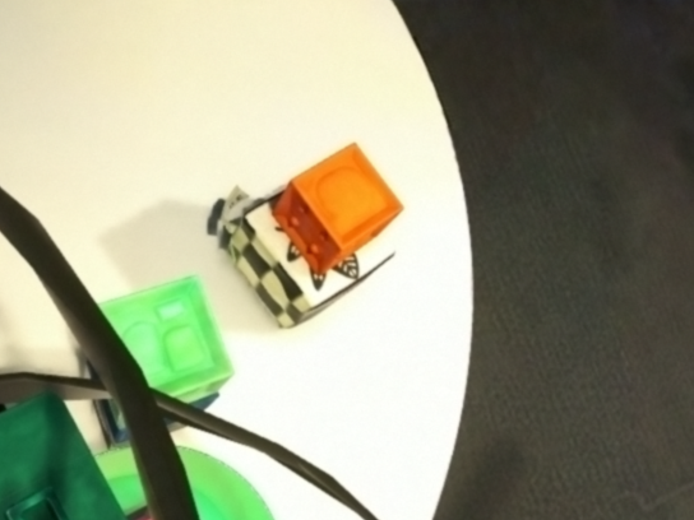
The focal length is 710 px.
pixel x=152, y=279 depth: 51.4cm
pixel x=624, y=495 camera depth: 143.1cm
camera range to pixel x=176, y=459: 7.1cm
